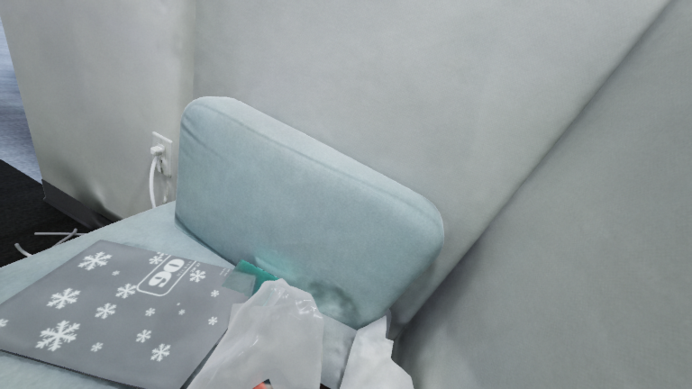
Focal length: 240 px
**Depth to the translucent bag at pixel <295, 337>, please.**
approx. 0.281 metres

**The point at <284, 77> is it farther from camera than the grey pouch at pixel <139, 303>?**
yes

**Could you estimate how far the point at <426, 45> is from the camera?**
approx. 0.343 metres

**distance from camera to the point at <121, 91>?**
approx. 0.660 metres

**Determine whether the point at <628, 175> is located at a distance greater than 0.4 metres from the camera.**
no

**The point at <24, 311> closer than 0.2 metres to the lens?**
no

**Estimate how far from the lens the point at <429, 230> is.**
approx. 0.339 metres

**Tell me how far into the scene the point at <73, 323> sits, measured from the camera.**
approx. 0.304 metres

